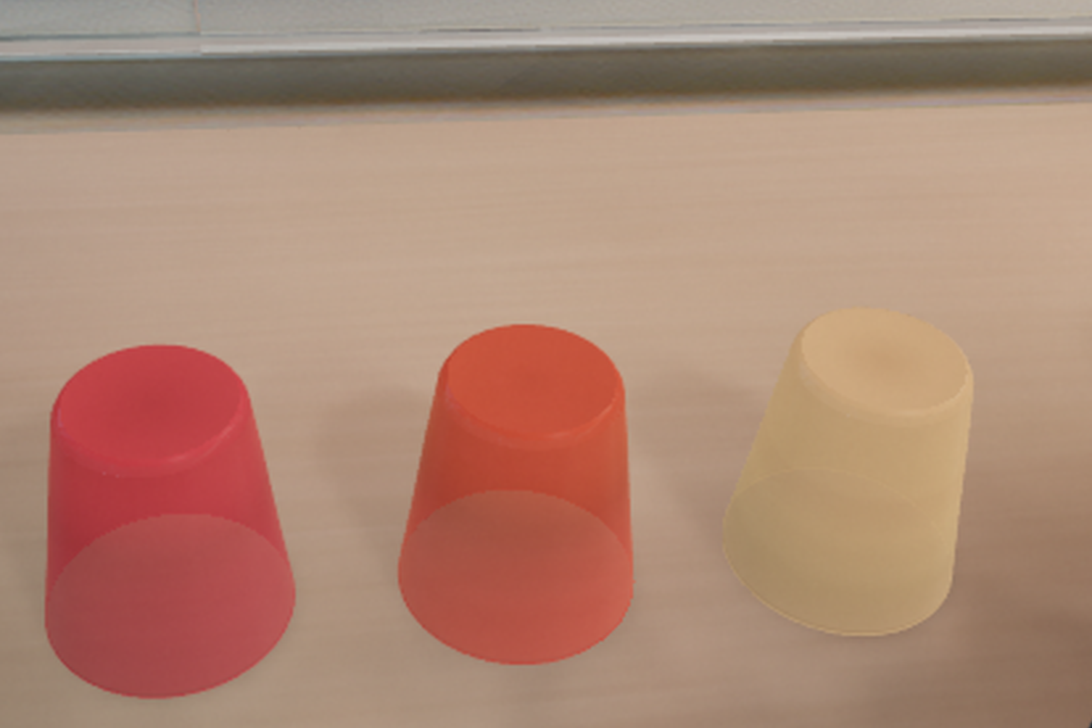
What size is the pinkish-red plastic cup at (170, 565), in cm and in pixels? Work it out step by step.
Real span ≈ 10.4 cm
Endpoints: (170, 346), (170, 698)
Span in pixels = 698 - 346 = 352 px
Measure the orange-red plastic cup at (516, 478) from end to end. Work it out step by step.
Real span ≈ 10.3 cm
Endpoints: (516, 325), (516, 664)
Span in pixels = 664 - 325 = 339 px
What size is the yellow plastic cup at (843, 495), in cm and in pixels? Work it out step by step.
Real span ≈ 10.4 cm
Endpoints: (828, 632), (866, 306)
Span in pixels = √((866 - 828)² + (632 - 306)²) = 328 px
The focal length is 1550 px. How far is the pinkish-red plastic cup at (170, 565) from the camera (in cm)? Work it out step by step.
Distance = focal length · real span / span in pixels = 1550 · 10.4 / 352 = 45.8 cm
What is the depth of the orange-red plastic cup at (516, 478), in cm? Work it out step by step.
Distance = focal length · real span / span in pixels = 1550 · 10.3 / 339 = 47.1 cm
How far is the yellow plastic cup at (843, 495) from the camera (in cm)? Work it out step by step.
Distance = focal length · real span / span in pixels = 1550 · 10.4 / 328 = 49.1 cm
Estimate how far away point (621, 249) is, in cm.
66.1
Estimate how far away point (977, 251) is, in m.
0.674
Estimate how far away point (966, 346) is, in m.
0.619
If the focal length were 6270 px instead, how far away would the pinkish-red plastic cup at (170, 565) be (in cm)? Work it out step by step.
Distance = focal length · real span / span in pixels = 6270 · 10.4 / 352 = 185.2 cm
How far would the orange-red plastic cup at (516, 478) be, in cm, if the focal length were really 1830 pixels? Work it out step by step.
Distance = focal length · real span / span in pixels = 1830 · 10.3 / 339 = 55.6 cm
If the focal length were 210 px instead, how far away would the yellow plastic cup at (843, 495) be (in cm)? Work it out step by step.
Distance = focal length · real span / span in pixels = 210 · 10.4 / 328 = 6.7 cm
